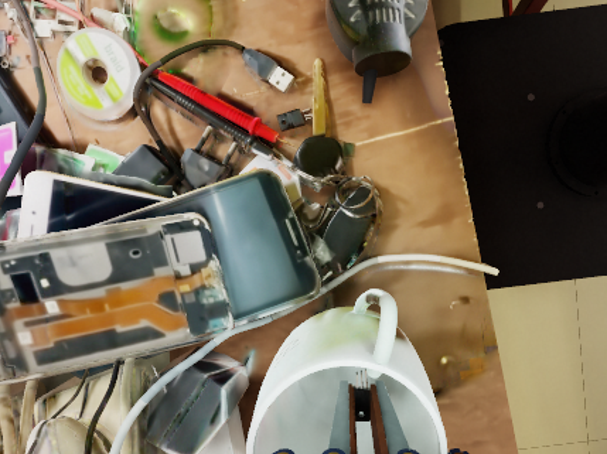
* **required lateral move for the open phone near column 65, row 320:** Left.
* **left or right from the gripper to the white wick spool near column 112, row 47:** Left.
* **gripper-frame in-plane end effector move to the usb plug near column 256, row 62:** 6.5 cm left / 19.9 cm up.
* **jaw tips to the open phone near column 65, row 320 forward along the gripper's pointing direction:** 0.6 cm.
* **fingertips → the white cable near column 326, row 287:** 7.2 cm.
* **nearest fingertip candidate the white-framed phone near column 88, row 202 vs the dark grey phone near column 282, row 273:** The dark grey phone.
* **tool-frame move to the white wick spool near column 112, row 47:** 15.4 cm left / 20.6 cm up / 3.7 cm forward.
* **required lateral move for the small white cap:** Left.
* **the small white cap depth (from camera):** 19.4 cm.
